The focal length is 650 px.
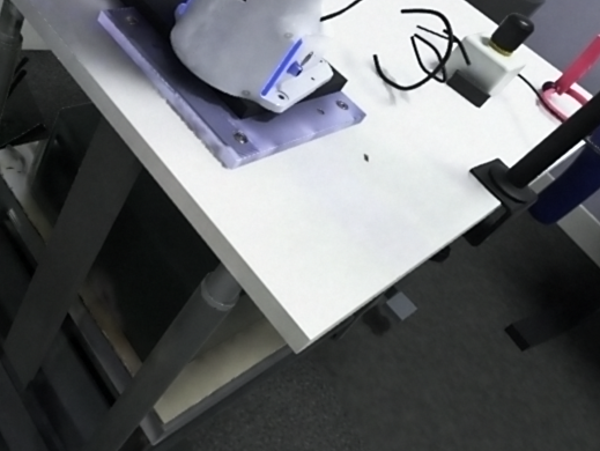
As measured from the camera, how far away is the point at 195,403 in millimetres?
969

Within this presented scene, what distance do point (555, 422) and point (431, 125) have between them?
1.218m

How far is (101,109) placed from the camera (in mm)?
648

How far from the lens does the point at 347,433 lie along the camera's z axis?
1528 mm

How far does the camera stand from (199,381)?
3.259ft

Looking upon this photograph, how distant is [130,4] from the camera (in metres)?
0.744

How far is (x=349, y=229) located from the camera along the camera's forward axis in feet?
2.299

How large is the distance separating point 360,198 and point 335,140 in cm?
9.1

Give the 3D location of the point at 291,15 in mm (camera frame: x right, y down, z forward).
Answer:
(-9, -214, 650)

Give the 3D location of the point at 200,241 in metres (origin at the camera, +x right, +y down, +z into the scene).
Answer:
(-0.141, 0.019, 0.906)

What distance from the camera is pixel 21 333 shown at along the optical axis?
978mm

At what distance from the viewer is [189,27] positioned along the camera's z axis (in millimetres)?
679

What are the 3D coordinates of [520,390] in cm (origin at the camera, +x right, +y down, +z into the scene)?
(52.8, 39.6, 192.7)

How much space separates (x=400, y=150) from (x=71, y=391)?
0.636 m

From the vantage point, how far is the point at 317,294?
0.615 meters
